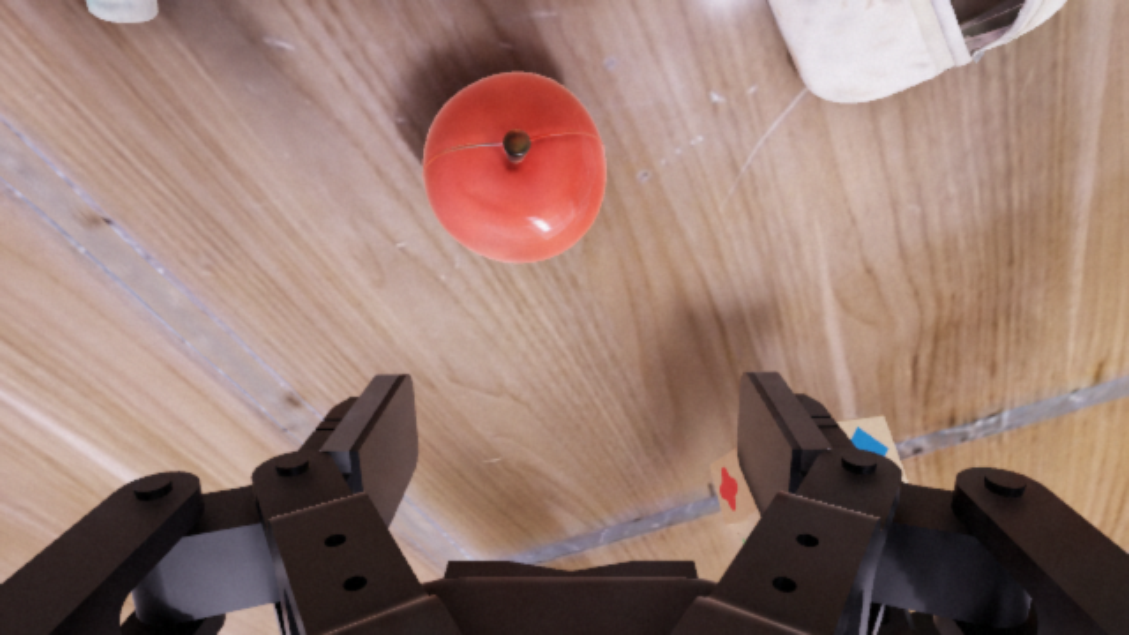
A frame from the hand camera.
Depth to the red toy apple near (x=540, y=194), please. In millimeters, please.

207

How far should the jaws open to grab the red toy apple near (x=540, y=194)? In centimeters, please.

5.4

